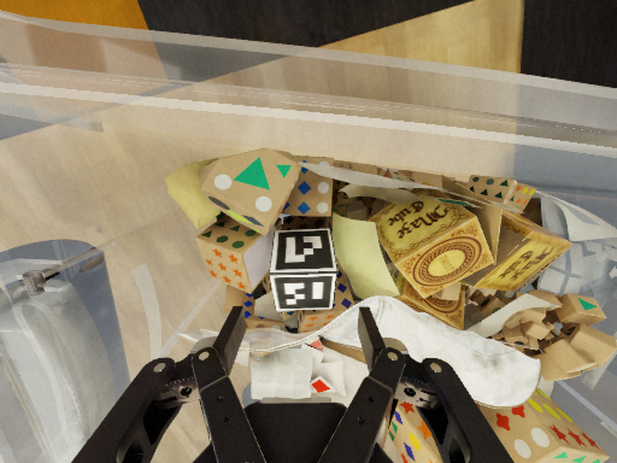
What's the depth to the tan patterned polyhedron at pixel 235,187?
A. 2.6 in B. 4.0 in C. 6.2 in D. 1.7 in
C
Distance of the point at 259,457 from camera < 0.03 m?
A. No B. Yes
A
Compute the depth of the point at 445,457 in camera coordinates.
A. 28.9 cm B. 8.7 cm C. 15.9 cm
B
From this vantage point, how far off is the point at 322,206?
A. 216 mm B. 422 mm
A
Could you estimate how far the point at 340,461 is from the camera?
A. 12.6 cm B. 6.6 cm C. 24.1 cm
B
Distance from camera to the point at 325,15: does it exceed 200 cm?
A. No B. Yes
A
